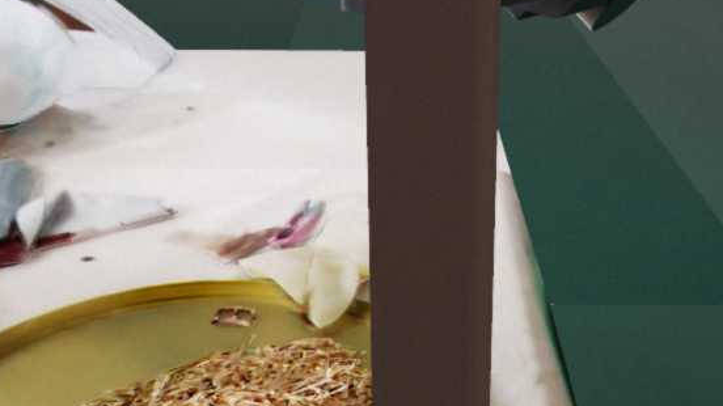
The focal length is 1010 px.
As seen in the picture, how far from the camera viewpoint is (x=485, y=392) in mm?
84

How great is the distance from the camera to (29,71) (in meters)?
0.986

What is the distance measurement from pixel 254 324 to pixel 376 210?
0.624m

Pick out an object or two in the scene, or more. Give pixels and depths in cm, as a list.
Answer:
- dark brown strap (440, 30): 7.3 cm

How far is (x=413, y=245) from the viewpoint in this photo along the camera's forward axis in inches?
3.12

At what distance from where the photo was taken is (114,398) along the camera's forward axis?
23.03 inches

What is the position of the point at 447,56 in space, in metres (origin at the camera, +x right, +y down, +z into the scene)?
(0.006, -0.011, 0.073)

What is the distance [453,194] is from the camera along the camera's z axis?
0.254ft

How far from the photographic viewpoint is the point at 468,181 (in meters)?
0.077

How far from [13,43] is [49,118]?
4.82 inches

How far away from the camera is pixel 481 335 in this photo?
82mm

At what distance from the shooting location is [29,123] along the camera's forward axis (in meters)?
1.062

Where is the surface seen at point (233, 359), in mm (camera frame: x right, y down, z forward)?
(-79, 97, 635)

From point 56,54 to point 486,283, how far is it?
3.348 feet
